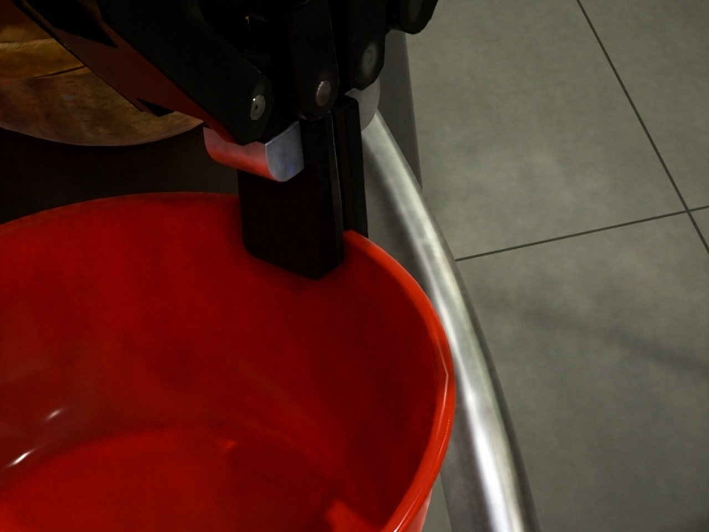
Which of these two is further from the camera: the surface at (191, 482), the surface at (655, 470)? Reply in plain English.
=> Checking the surface at (191, 482) against the surface at (655, 470), the farther from the camera turns out to be the surface at (655, 470).
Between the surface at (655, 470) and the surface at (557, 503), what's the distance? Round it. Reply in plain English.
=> Going straight from the surface at (655, 470) to the surface at (557, 503) covers 9 cm.
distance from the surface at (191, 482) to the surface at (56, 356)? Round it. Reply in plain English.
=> The 3D distance between the surface at (191, 482) and the surface at (56, 356) comes to 4 cm.
